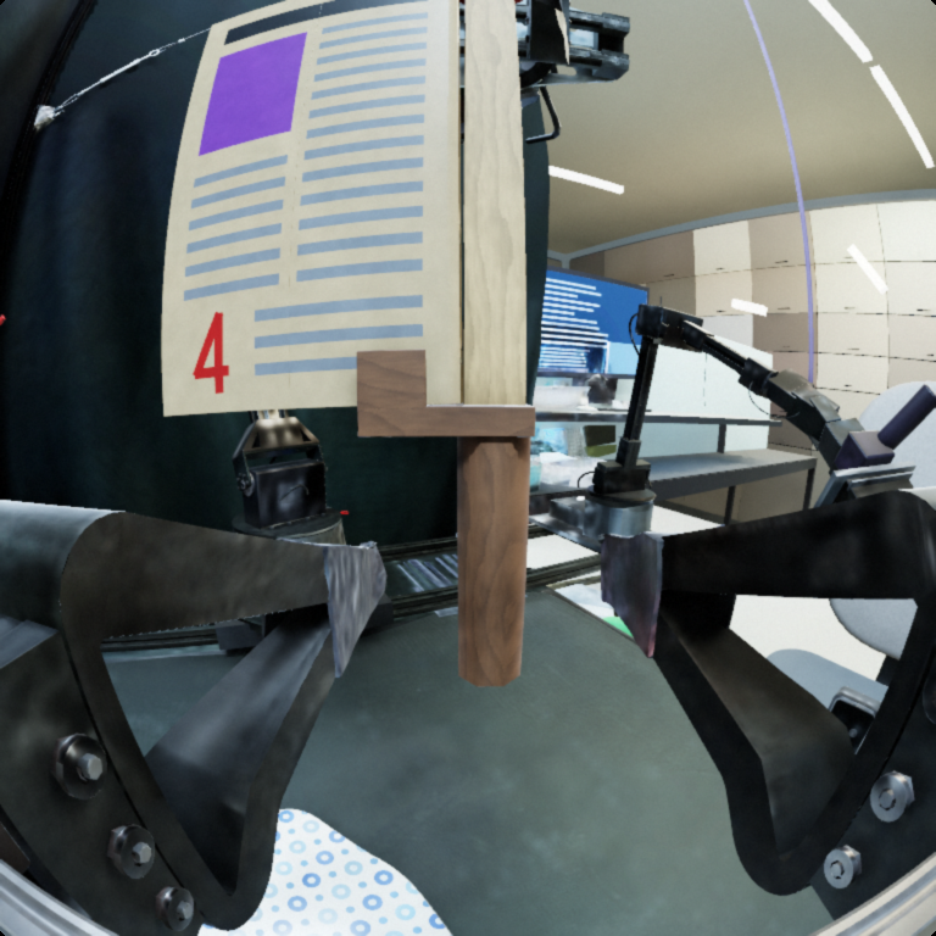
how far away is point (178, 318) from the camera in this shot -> 10.4 cm.
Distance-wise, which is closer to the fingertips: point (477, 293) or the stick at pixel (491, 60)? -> Point (477, 293).
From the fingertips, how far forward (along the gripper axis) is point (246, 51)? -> 1.4 cm.
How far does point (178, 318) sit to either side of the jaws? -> Left: 8.6 cm.
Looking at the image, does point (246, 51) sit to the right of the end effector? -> No.
